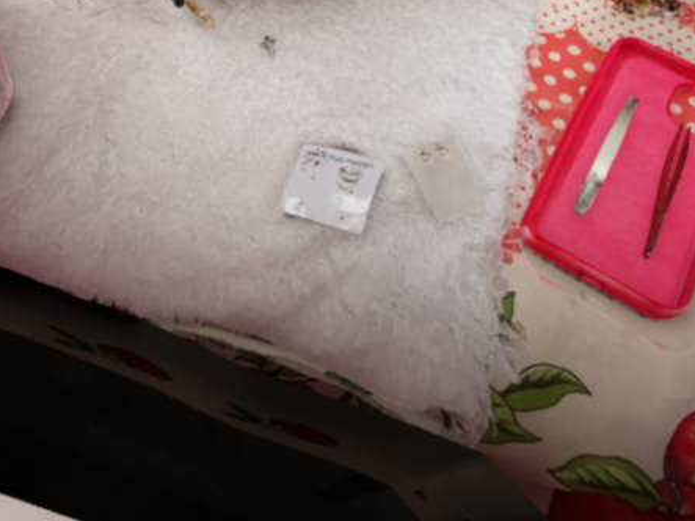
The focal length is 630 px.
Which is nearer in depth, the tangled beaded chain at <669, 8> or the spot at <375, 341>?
spot at <375, 341>

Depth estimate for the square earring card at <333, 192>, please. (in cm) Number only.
29.4

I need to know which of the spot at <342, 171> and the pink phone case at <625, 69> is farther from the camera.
pink phone case at <625, 69>

